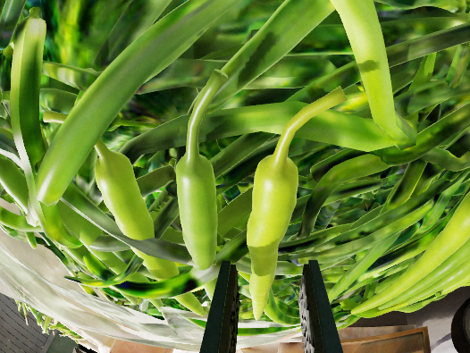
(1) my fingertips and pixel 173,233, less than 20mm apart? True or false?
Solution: False.
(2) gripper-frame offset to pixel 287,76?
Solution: Right by 7mm; up by 81mm; forward by 26mm.
